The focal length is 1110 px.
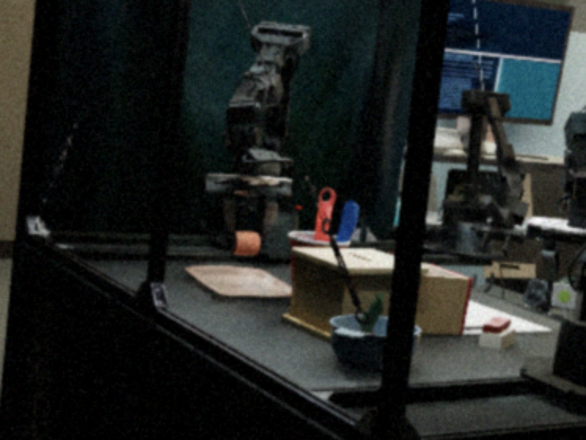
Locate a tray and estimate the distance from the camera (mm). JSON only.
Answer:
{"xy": [231, 280], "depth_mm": 1919}

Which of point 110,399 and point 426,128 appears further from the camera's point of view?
point 110,399

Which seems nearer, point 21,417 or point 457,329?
point 457,329

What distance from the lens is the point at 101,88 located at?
214.6 cm

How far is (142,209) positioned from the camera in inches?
89.54

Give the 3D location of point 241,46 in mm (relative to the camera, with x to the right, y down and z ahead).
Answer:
(-111, -370, 2360)

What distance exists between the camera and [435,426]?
47.93 inches

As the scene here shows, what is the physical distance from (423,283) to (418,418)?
0.40 metres

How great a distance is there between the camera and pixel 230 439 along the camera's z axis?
8.141 ft

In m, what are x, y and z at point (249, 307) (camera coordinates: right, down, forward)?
(-0.068, 0.136, 1.737)

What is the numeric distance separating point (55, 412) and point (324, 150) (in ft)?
2.57

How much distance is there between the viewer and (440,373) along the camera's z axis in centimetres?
144.9

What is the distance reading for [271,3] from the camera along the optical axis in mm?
2320

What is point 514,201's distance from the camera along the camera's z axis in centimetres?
224.2

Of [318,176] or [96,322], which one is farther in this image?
[318,176]

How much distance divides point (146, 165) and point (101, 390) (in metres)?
0.47

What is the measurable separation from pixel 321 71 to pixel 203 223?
0.42m

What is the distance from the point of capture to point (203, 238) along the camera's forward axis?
2.29 m
